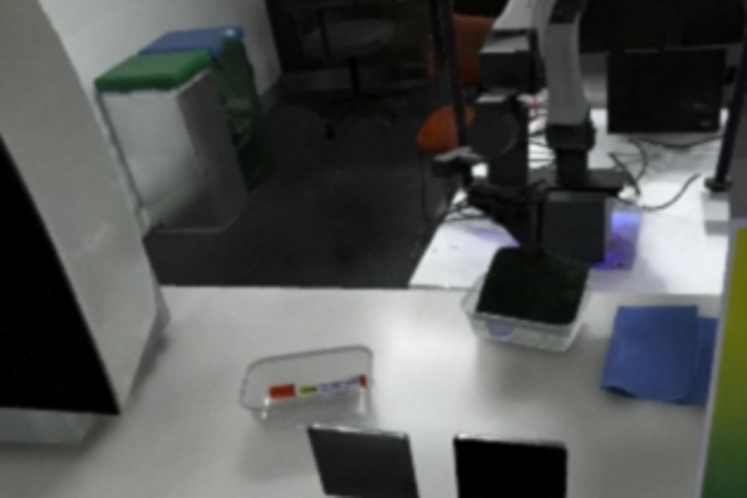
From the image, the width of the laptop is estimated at 0.9 ft.
